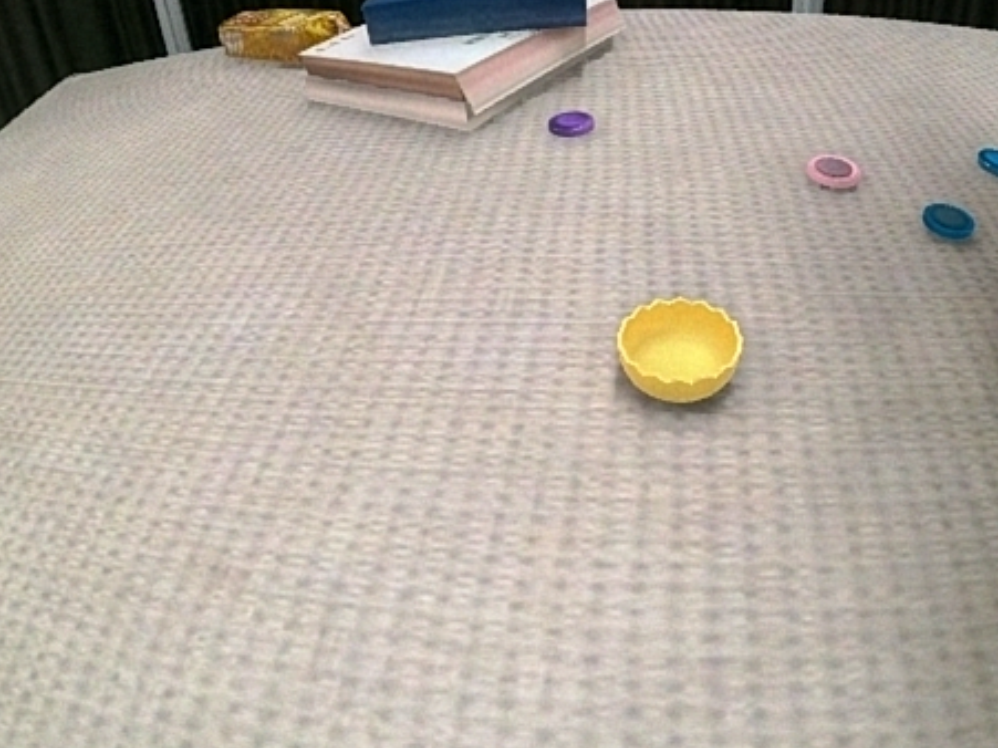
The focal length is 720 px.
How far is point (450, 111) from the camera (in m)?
0.459
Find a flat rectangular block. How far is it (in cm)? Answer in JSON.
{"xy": [474, 82], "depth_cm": 45.0}
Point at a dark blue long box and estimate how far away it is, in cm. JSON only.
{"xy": [397, 16], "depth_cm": 49.1}
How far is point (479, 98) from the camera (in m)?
0.454
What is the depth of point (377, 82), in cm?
48.8
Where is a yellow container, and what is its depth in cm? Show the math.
Pixel: (689, 359)
Edges: (617, 349), (740, 349)
Span in pixels = 740 - 617 = 123 px
True span ~ 4.7 cm
Distance from the camera = focal length * true span / span in pixels = 720 * 4.7 / 123 = 27.5 cm
